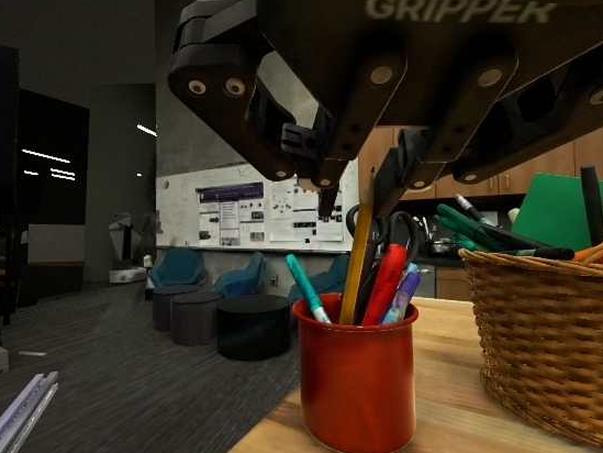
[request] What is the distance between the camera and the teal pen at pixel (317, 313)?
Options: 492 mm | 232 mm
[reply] 232 mm
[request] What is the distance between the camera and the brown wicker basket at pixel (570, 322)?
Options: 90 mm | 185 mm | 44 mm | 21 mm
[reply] 185 mm
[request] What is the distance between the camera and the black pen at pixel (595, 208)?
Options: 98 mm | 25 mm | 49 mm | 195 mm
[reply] 195 mm
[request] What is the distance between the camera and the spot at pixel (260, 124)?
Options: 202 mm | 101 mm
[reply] 101 mm
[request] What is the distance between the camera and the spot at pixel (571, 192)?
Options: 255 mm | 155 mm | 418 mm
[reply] 255 mm
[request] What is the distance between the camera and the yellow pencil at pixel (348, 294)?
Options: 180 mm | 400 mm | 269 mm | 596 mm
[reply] 180 mm
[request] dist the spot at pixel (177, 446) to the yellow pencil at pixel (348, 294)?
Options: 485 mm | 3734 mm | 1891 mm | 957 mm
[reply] 1891 mm
